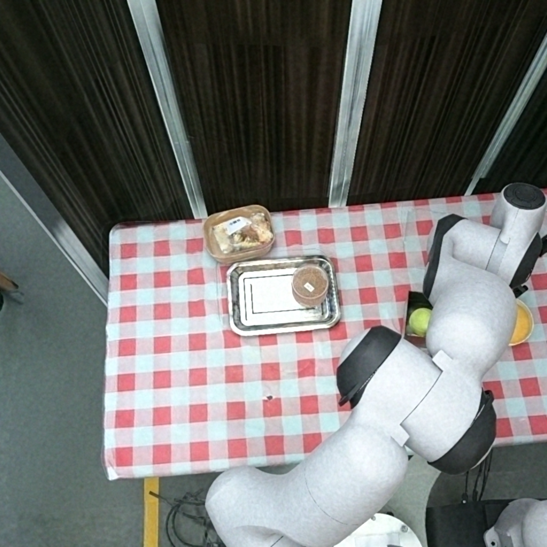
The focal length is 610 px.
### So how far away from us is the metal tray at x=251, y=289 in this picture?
143.9 cm.

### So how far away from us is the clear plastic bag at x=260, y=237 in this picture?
143.4 cm.

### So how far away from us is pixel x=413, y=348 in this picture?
77.9 cm.

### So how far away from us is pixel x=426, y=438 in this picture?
74.3 cm.

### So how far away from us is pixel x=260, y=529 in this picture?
83.8 cm.

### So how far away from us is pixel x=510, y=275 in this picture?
102.0 cm.

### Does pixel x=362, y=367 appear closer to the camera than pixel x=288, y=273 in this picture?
Yes.

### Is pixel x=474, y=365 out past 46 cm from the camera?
Yes.

